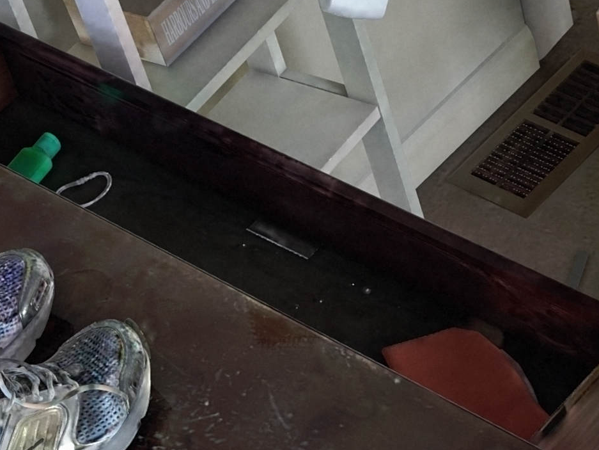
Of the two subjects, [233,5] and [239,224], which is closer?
[239,224]

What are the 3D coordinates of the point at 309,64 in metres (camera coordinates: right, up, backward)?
(0.011, 0.190, -3.319)

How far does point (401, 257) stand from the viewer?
2.478m

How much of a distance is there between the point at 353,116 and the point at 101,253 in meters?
0.704

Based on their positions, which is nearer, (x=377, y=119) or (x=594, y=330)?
(x=594, y=330)

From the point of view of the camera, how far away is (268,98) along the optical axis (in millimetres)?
3143

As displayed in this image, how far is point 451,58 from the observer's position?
11.574 feet

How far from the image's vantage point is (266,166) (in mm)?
2540

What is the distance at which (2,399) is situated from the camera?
219.8 cm

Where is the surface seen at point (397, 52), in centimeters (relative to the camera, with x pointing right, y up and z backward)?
(12.0, 21.2, -343.9)

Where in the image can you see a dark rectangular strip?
(268, 226)

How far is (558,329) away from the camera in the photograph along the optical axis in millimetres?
2371

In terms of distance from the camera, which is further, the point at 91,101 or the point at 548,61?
the point at 548,61

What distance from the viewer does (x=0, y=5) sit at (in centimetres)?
278.9

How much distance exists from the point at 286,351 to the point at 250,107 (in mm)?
864

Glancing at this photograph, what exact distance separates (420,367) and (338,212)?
17.5 cm

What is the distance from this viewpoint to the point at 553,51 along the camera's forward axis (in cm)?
367.6

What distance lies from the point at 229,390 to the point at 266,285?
10.39 inches
